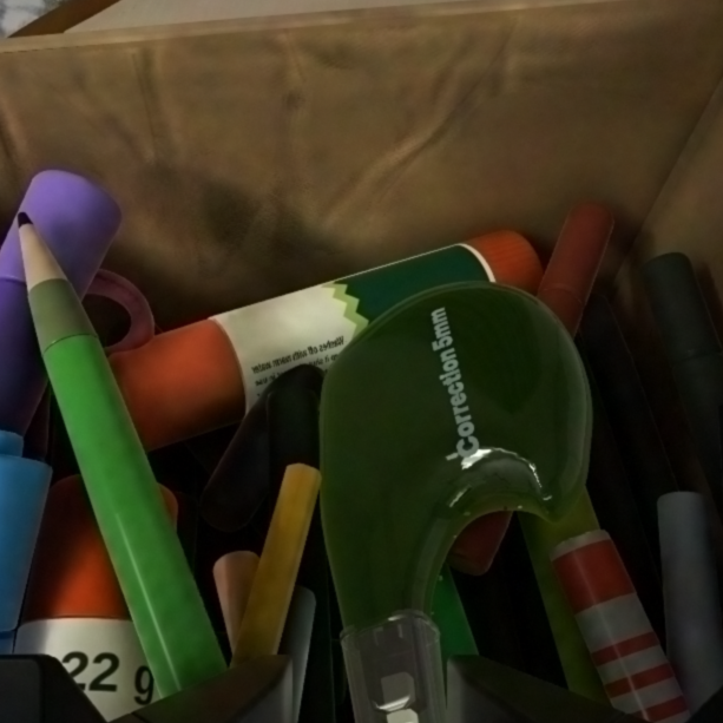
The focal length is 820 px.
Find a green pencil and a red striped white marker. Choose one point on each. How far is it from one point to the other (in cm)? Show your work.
Green pencil: pixel (137, 537), depth ~ 11.5 cm
Red striped white marker: pixel (624, 628), depth ~ 14.0 cm
Gap in the image plane ~ 8.0 cm
Depth gap = 14.0 - 11.5 = 2.5 cm
Total distance = sqrt(gap in the image plane**2 + depth gap**2) = sqrt(8.0**2 + 2.5**2) = 8.4 cm
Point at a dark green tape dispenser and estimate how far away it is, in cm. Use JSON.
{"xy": [468, 402], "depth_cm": 13.8}
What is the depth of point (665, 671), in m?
0.138
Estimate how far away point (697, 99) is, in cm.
18.2
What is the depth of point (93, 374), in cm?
12.5
